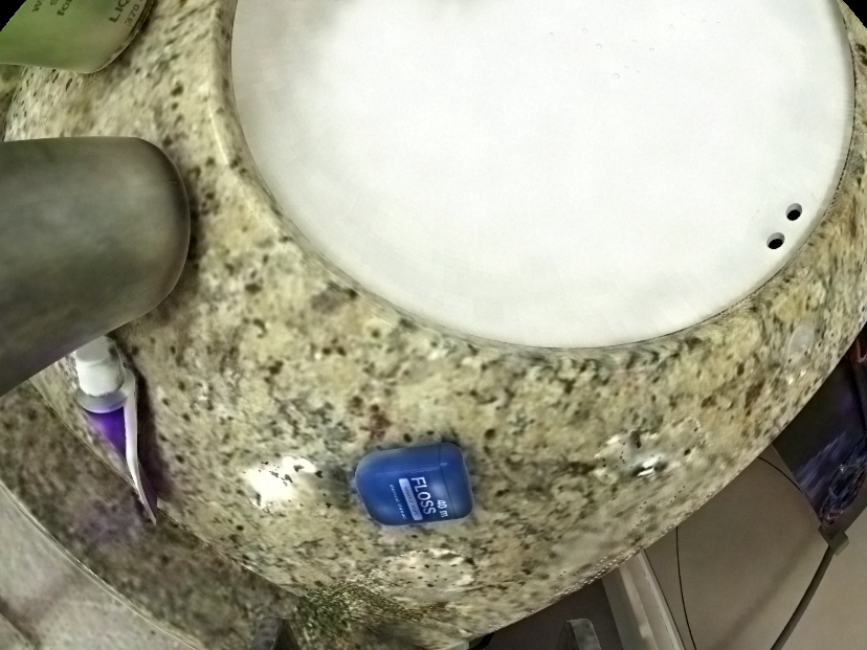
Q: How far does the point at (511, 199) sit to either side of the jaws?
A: 5.2 cm right to line up with the point at (511, 199).
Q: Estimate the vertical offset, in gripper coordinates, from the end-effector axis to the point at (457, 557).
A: The up/down offset of the point at (457, 557) from the tool axis, in the tool frame, is 7.4 cm down.
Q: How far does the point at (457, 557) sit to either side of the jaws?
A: 1.7 cm right to line up with the point at (457, 557).
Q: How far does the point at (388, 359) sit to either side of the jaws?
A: 1.7 cm left to line up with the point at (388, 359).
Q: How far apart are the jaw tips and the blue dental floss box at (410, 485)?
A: The gap is 7.4 cm.
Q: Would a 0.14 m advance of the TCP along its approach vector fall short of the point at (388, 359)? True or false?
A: False.
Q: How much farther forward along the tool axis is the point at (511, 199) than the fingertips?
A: It's 17.3 cm.
